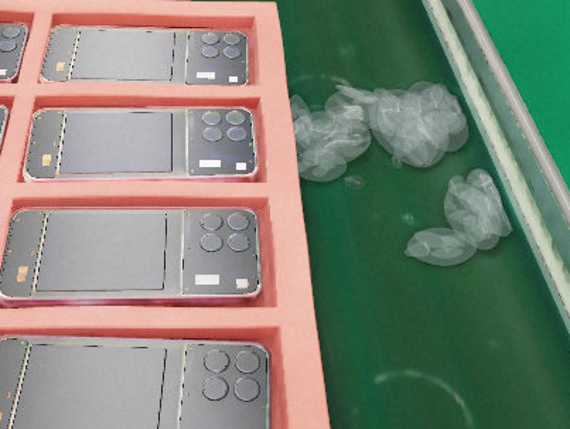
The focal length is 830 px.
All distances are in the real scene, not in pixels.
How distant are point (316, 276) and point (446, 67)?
0.283 m

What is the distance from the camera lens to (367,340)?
22.18 inches

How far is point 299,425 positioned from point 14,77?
14.36 inches

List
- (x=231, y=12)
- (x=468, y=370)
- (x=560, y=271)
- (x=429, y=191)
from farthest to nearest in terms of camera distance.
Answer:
1. (x=231, y=12)
2. (x=429, y=191)
3. (x=560, y=271)
4. (x=468, y=370)

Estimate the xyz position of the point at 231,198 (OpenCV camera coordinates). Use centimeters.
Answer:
(-3.7, -1.1, 57.3)

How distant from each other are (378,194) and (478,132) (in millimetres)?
122

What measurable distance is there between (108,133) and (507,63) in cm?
36.0

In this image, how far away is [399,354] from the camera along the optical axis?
0.557 m

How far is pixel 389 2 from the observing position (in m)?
0.839

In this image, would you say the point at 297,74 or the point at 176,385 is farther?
the point at 297,74

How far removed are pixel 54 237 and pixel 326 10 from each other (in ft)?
1.318

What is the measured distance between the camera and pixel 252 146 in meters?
0.611

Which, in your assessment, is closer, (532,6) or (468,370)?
(468,370)

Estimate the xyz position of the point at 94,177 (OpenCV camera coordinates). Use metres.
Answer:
(-0.134, -0.026, 0.581)

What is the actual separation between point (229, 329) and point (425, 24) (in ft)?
1.443

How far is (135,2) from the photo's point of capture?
0.718m

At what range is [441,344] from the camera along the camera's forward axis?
1.854 feet

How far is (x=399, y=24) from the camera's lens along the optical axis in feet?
2.668

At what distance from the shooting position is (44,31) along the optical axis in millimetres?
684

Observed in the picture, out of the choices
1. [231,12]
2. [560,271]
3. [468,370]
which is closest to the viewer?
[468,370]

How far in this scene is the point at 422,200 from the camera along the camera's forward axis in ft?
2.149

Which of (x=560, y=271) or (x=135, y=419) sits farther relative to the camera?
(x=560, y=271)

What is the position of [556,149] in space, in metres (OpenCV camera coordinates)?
(0.218, -0.052, 0.666)
